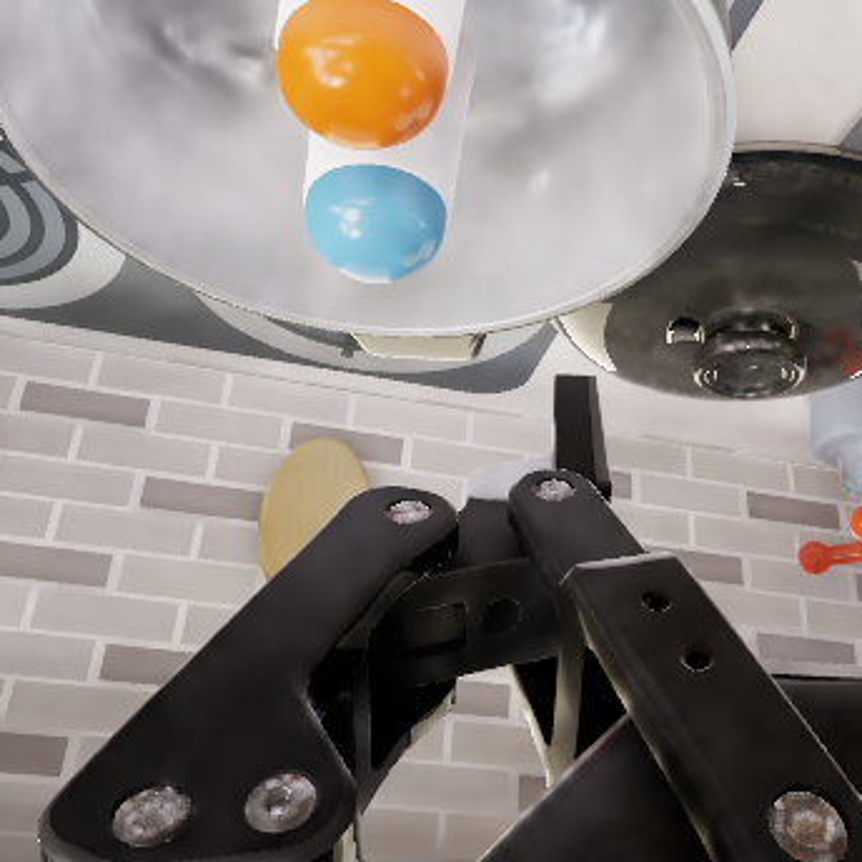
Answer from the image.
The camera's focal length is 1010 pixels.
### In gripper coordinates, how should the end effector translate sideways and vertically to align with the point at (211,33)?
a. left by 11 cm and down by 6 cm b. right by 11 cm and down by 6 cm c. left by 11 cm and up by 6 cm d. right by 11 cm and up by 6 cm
c

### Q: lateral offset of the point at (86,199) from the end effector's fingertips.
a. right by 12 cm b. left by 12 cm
b

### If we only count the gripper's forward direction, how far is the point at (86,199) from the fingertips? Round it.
3 cm

